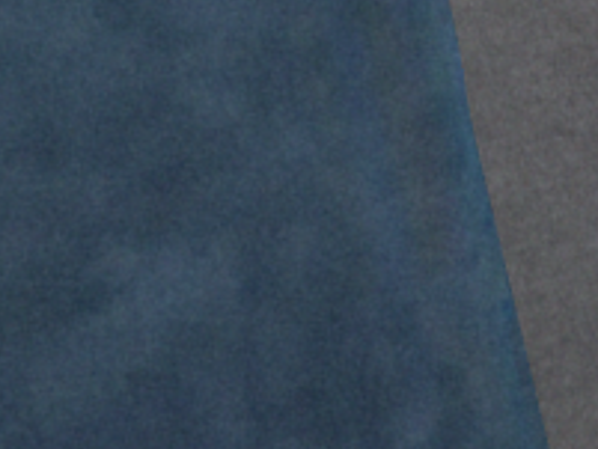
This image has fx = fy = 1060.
- does the surface at (218, 405) exceed 20 inches in distance from the camera
Write 1 for yes and 0 for no.
- 0
- Judging from the image, how far is the surface at (313, 411) from the surface at (156, 376)? Use a full sentence.
- The distance from the surface at (313, 411) to the surface at (156, 376) is 1.4 inches.
- What's the depth to the surface at (153, 396)? Use a full sentence.
- The surface at (153, 396) has a depth from the camera of 7.6 inches.
- Is the surface at (156, 376) more distant from the camera than 5.6 inches? Write 1 for yes and 0 for no.
- 1
- Find the depth of the surface at (156, 420). Use a full sentence.
- From the viewpoint of this photo, the surface at (156, 420) is 7.6 inches away.
- From the camera's point of view, is the surface at (132, 322) more than 20 inches away? Write 1 for yes and 0 for no.
- 0
